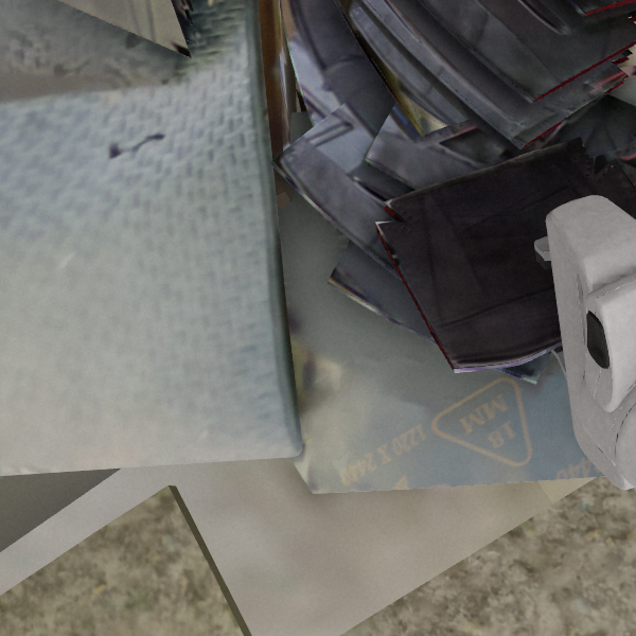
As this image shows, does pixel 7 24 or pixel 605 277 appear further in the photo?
pixel 7 24

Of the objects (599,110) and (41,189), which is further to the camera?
(41,189)

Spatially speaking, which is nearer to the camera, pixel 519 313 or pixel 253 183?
pixel 519 313

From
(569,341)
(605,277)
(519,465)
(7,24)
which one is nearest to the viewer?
(605,277)

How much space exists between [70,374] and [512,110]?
0.432 m

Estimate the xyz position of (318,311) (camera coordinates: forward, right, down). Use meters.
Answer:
(0.840, 0.001, -0.006)

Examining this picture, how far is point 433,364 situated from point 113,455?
0.279m

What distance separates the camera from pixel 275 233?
81.5 centimetres

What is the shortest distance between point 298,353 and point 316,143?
0.178m

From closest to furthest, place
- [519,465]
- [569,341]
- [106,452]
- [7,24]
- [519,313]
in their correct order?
1. [569,341]
2. [519,313]
3. [519,465]
4. [106,452]
5. [7,24]

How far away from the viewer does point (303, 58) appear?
86.8cm

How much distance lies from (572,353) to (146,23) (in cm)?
45.2

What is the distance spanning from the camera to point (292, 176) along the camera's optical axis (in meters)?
0.810

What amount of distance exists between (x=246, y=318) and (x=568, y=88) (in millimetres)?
328

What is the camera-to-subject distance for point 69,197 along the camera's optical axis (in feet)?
2.820

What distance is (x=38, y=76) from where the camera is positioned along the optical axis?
886mm

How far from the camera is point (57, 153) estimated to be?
86.8 centimetres

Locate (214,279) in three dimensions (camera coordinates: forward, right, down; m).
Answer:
(0.823, -0.086, -0.033)

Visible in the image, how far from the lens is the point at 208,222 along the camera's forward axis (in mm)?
825

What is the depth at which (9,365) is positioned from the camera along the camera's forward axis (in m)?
0.860

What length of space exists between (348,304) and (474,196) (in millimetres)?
147

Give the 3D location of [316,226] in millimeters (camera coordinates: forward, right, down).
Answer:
(858, -1, -80)

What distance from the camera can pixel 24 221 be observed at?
2.849ft
